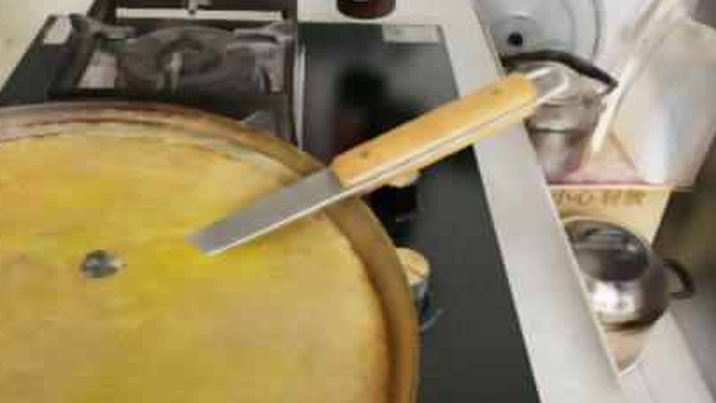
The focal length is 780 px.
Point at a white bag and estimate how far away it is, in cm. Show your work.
Position in the image: (685, 83)
Edge pixels: (640, 175), (713, 30)
Apparent size = sqrt((713 - 640)^2 + (175 - 30)^2) = 162 px
Real size: about 29.3 cm
Distance = focal length * real size / apparent size = 780 * 29.3 / 162 = 141.1 cm
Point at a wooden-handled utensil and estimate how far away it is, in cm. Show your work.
Position in the image: (461, 129)
Edge pixels: (368, 141), (388, 182)
Apparent size = sqrt((388 - 368)^2 + (182 - 141)^2) = 46 px
Real size: about 2.2 cm
Distance = focal length * real size / apparent size = 780 * 2.2 / 46 = 37.3 cm
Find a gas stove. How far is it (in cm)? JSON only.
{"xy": [234, 101], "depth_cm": 64.9}
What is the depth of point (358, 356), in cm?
31.3
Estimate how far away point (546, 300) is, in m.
0.563
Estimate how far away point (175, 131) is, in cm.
42.8
